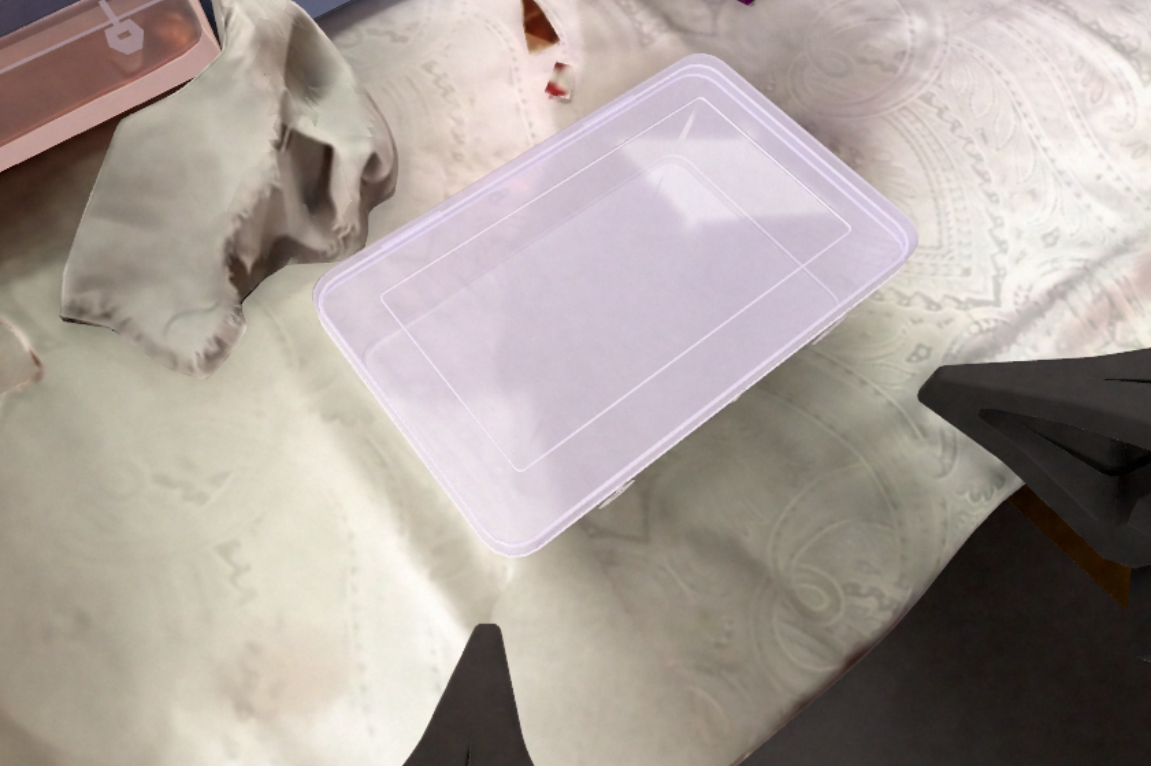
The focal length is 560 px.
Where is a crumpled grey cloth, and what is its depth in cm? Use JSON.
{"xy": [286, 123], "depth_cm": 17.8}
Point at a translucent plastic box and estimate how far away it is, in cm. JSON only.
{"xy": [528, 302], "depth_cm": 16.0}
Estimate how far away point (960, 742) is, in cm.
37.0
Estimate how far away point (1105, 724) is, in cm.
37.3
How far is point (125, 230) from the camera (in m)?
0.188
